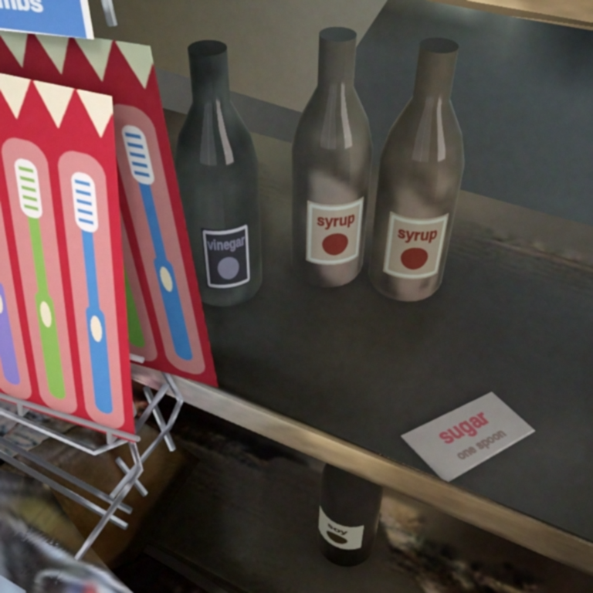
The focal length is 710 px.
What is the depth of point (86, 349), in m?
0.40
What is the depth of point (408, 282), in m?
0.53
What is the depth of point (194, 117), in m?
0.45
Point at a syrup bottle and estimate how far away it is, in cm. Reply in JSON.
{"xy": [340, 150], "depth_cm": 47.4}
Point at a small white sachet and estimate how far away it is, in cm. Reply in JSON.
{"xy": [439, 445], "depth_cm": 44.1}
